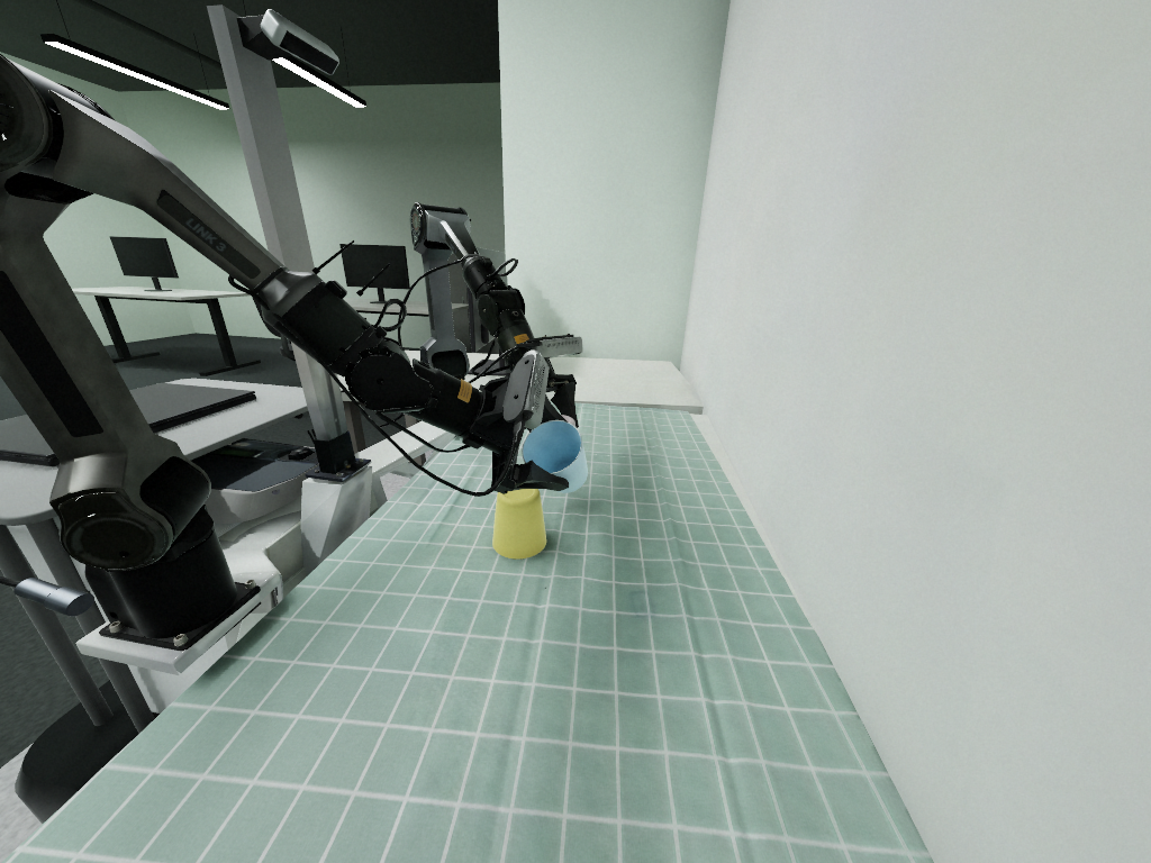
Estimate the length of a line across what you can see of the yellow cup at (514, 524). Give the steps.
Physical size: about 6.5 cm
Endpoints: (494, 524), (543, 524)
Apparent size = 543 - 494 = 49 px
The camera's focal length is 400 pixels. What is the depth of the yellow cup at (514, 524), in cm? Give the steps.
Distance from the camera = focal length * physical size / apparent size = 400 * 6.5 / 49 = 53.1 cm
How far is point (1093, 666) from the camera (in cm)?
19.1
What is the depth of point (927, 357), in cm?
31.2
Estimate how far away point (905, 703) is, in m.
0.305
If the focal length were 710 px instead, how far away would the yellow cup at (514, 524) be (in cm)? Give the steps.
Distance from the camera = focal length * physical size / apparent size = 710 * 6.5 / 49 = 94.2 cm
